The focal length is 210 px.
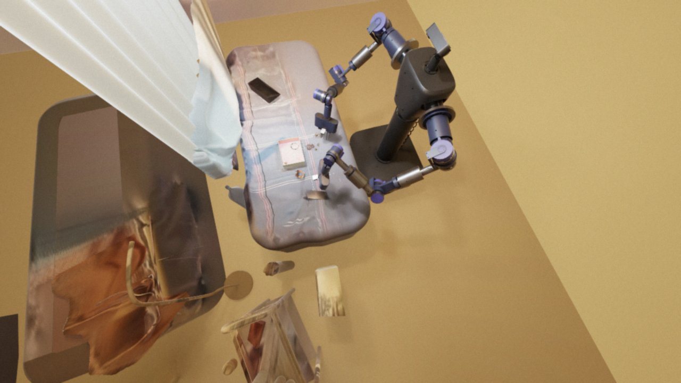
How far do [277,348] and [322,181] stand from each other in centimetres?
95.8

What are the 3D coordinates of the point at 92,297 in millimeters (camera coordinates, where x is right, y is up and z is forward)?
(-1387, -590, 1201)

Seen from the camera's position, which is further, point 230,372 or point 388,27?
point 388,27

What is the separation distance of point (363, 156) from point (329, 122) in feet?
1.984

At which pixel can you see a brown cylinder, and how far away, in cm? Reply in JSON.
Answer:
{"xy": [273, 267], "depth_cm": 132.3}

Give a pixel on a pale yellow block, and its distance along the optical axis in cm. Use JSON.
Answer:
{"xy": [327, 299], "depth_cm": 136.4}

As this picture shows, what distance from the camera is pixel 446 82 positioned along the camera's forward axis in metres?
1.044

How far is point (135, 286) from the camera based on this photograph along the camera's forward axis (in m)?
1.241

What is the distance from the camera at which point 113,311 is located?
1.156 m

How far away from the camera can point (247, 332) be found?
120.3cm

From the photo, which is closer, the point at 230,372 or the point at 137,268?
the point at 230,372

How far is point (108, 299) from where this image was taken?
121.9 cm

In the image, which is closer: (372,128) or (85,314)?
(85,314)

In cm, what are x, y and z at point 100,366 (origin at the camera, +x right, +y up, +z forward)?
(-122.0, -89.0, 109.4)

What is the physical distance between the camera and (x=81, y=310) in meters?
1.176

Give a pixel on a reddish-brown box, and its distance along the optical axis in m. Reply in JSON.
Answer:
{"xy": [259, 325], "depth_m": 1.161}

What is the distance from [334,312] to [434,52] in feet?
5.167

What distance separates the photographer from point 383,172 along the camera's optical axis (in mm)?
1877

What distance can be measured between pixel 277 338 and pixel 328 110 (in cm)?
135.3

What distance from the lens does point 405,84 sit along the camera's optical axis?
1.147m

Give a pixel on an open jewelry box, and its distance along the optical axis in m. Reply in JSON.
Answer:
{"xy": [297, 156], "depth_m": 1.532}

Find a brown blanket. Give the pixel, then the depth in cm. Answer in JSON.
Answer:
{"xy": [89, 285], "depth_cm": 121.4}

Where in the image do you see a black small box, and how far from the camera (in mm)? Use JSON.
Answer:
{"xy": [256, 88], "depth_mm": 1610}
